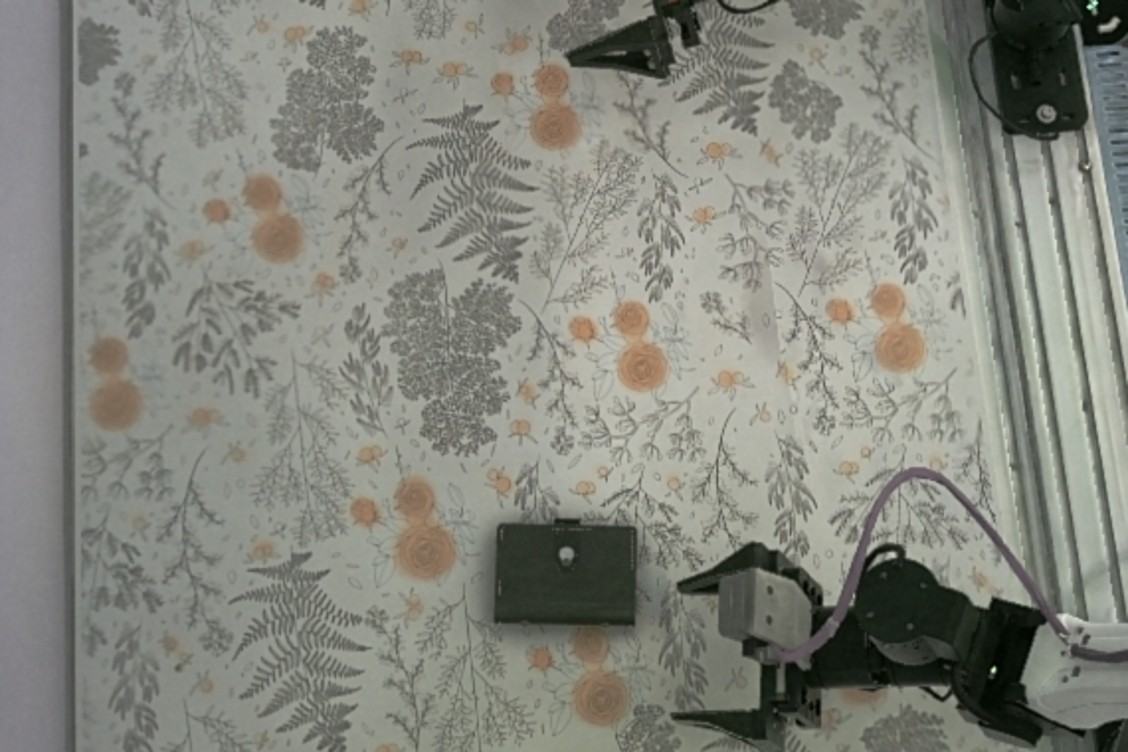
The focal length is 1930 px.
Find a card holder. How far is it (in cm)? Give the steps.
Position in the image: (568, 578)
Edge pixels: (494, 570), (637, 574)
Apparent span = sqrt((637 - 494)^2 + (574 - 570)^2) = 143 px
Physical span ≈ 10.6 cm
Depth = focal length * physical span / apparent span = 1930 * 10.6 / 143 = 143.1 cm
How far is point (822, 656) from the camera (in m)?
1.310
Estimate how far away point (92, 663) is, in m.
1.431
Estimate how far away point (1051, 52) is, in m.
1.588
